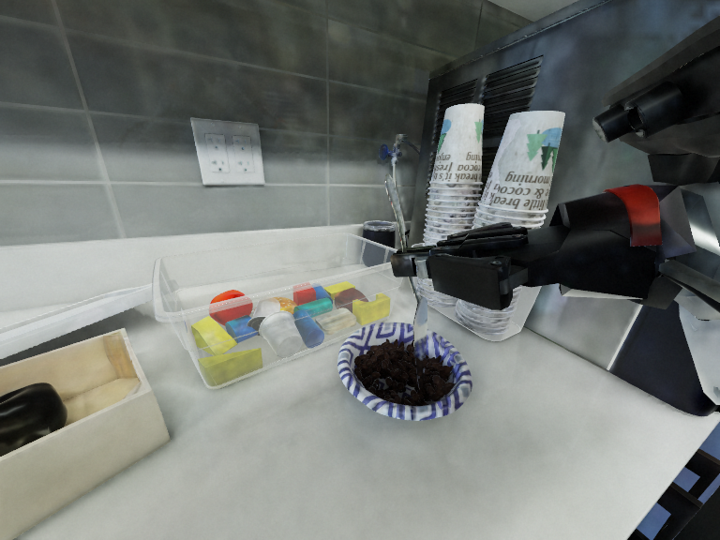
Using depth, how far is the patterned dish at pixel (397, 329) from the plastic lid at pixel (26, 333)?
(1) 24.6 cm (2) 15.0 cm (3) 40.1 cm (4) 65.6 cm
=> (3) 40.1 cm
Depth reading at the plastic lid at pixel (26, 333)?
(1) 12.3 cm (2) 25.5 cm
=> (2) 25.5 cm
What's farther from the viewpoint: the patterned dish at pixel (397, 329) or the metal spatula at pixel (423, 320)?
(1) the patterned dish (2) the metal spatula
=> (1) the patterned dish
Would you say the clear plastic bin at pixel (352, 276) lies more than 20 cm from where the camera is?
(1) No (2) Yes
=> (2) Yes
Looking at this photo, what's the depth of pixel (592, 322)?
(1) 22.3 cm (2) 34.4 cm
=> (2) 34.4 cm
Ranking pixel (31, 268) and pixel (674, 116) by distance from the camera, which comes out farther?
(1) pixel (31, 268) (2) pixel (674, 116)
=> (1) pixel (31, 268)
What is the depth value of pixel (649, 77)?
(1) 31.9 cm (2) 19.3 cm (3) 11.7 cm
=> (3) 11.7 cm
